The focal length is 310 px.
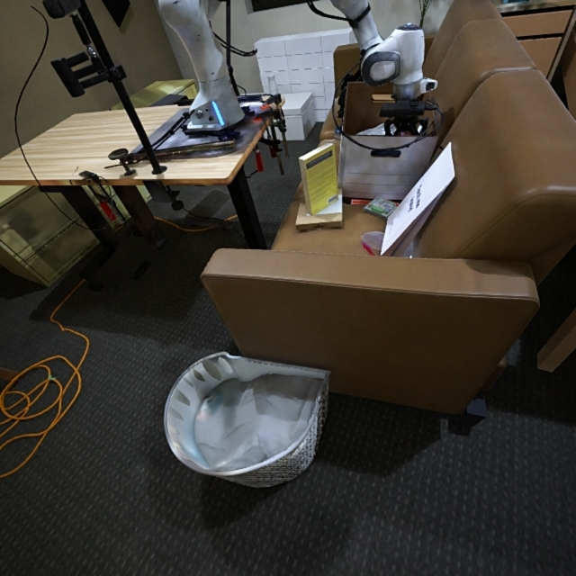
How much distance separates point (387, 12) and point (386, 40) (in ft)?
6.257

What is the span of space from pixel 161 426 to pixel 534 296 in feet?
4.230

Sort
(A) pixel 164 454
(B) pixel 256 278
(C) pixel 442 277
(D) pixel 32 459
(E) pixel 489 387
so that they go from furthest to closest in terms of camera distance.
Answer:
(D) pixel 32 459
(A) pixel 164 454
(E) pixel 489 387
(B) pixel 256 278
(C) pixel 442 277

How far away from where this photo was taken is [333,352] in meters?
0.858

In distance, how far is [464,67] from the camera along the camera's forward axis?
989mm

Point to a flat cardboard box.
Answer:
[329, 212]

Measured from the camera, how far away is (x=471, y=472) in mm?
970

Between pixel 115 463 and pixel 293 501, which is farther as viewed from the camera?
pixel 115 463

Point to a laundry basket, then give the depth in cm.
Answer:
(235, 436), 94.9 cm

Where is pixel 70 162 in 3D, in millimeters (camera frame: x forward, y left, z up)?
(1238, 869, 502)

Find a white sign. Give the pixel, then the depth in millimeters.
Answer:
[418,208], 863 millimeters

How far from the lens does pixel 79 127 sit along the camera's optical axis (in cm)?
153.1

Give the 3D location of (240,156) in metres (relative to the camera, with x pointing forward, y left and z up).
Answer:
(1.027, 0.157, 0.437)

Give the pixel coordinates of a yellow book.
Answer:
(324, 162)

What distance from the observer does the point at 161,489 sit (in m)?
1.094

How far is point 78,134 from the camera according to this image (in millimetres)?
1458

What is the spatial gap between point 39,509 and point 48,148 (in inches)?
58.00

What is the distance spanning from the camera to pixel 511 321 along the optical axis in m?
0.592

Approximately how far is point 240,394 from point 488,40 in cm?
143.0

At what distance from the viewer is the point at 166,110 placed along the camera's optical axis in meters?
1.488

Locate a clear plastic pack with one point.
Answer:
(379, 210)

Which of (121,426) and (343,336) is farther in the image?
(121,426)
